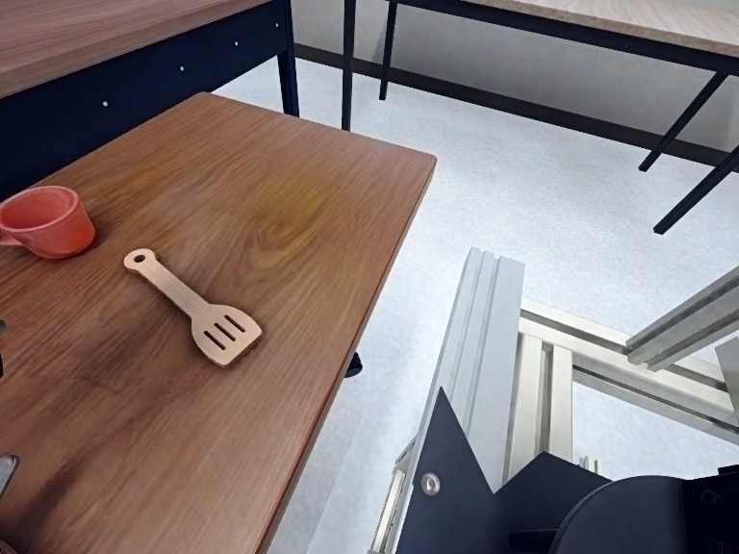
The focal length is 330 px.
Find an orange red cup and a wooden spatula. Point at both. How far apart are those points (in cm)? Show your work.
Orange red cup: at (54, 236), depth ≈ 27.6 cm
Wooden spatula: at (206, 322), depth ≈ 26.2 cm
Offset in the image plane ≈ 15.4 cm
Depth offset = 27.6 − 26.2 = 1.4 cm
Total distance = √(offset in the image plane² + depth offset²) = √(15.4² + 1.4²) = 15.5 cm
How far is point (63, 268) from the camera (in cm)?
29.3
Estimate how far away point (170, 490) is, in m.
0.200
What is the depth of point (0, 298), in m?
0.269
